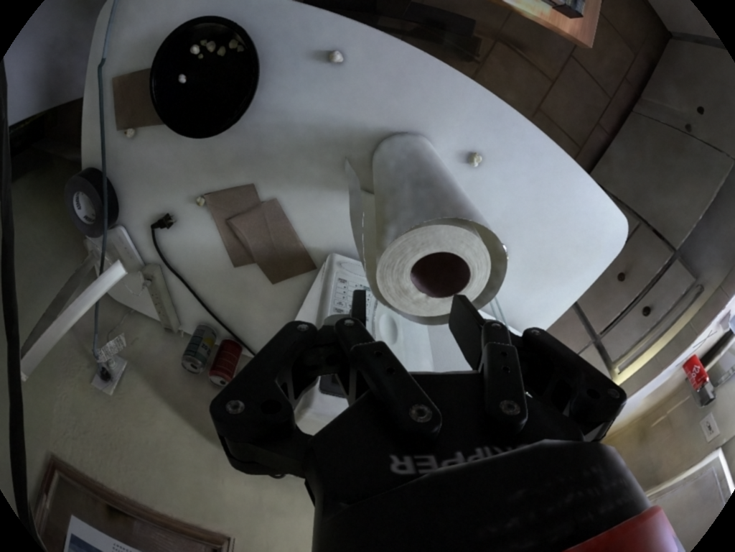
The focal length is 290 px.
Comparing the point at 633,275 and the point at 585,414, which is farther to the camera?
the point at 633,275

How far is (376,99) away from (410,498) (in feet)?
1.435

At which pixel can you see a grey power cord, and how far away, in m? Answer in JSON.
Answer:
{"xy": [103, 143], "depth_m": 0.340}

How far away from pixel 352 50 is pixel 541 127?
3.571ft

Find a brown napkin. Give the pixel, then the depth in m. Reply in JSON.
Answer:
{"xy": [219, 201], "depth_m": 0.462}

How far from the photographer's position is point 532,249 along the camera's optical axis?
52.2cm

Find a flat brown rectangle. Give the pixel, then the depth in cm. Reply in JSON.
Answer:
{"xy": [270, 254], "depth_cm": 53.5}

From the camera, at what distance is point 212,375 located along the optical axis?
61.9 cm

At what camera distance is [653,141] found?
0.696 meters

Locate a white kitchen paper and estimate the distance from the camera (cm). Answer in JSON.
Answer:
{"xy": [419, 237], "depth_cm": 18.8}

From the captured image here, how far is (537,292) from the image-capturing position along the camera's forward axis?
1.951 feet

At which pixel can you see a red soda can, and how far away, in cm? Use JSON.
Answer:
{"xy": [226, 366], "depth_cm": 64.3}

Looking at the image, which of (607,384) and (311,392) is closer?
(607,384)

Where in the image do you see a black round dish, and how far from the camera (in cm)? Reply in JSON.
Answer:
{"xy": [222, 90], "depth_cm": 34.2}

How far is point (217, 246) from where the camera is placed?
20.72 inches

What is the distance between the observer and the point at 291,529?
468 millimetres

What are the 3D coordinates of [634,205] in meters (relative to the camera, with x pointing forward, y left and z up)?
(0.784, -1.042, 0.273)

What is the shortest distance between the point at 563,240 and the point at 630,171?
0.840 metres

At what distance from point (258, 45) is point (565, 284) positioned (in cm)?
76.2

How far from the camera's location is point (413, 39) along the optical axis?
826 millimetres

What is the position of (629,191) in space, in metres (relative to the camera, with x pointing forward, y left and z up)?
(0.815, -1.059, 0.341)

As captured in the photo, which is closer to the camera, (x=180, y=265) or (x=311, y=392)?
(x=311, y=392)

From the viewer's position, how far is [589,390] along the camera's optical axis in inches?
3.02
